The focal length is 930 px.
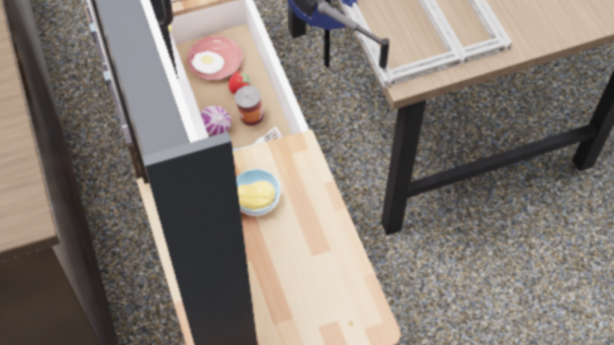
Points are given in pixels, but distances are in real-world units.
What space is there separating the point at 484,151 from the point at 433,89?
1.978 feet

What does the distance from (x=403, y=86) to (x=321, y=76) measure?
0.701 meters

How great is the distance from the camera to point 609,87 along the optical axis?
6.090ft

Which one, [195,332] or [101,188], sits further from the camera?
[101,188]

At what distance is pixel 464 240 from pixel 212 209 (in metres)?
1.149

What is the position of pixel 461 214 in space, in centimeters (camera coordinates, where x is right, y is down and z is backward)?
(33.7, 9.1, -202.4)

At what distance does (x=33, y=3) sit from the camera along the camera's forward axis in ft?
7.784

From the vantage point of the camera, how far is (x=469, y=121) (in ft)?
7.084

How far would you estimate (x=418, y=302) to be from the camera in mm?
1908

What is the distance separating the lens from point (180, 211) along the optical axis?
911mm

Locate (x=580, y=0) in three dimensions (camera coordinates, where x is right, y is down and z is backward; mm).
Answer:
(482, -302, -1652)

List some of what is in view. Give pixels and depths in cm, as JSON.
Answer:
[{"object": "red plate", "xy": [228, 44], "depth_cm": 169.4}, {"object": "yellow food", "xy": [267, 193], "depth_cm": 138.0}]

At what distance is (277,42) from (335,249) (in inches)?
40.28

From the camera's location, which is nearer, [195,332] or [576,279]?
[195,332]

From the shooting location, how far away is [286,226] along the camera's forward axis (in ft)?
4.588

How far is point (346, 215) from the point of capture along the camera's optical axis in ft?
4.622

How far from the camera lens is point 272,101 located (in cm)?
163.2

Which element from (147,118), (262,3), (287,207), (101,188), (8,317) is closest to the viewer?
(147,118)
